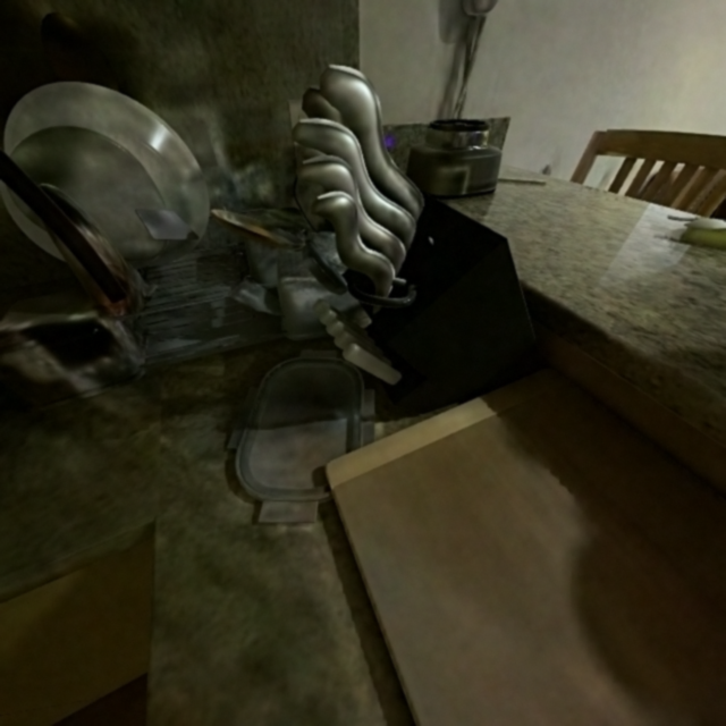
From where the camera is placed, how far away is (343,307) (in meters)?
0.439

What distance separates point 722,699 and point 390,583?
0.709ft

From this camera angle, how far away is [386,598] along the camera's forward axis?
0.725ft

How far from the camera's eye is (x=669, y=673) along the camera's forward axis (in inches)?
7.59

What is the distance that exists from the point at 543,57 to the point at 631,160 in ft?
1.293

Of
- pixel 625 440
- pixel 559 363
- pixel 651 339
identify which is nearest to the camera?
pixel 651 339

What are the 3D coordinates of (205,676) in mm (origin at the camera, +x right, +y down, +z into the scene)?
(-111, 222, 204)

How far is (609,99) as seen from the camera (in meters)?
0.911

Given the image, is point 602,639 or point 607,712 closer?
point 607,712

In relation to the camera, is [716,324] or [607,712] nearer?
[607,712]

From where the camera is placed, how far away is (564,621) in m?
0.211

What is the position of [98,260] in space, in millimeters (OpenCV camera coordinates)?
(-299, -116, 326)

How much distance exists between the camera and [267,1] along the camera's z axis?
484 millimetres

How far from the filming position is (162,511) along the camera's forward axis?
0.282 m

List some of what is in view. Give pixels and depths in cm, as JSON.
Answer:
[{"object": "dark grey round appliance", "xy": [433, 169], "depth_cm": 58.1}, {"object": "wooden chair", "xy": [715, 155], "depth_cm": 74.9}]

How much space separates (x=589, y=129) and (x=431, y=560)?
4.470 ft

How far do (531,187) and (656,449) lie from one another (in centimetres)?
62.9

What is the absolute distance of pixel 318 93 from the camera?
212 millimetres
